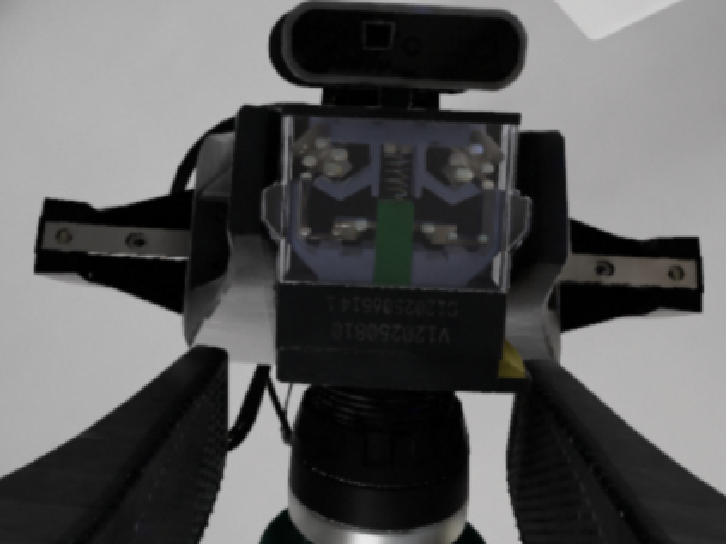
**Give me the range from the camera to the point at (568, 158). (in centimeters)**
76.4 centimeters

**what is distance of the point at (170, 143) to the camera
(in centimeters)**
75.1 centimeters

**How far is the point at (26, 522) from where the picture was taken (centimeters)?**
6.6 centimeters

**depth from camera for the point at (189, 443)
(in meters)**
0.099 meters

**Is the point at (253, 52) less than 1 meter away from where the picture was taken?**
Yes

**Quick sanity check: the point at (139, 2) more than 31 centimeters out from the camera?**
Yes

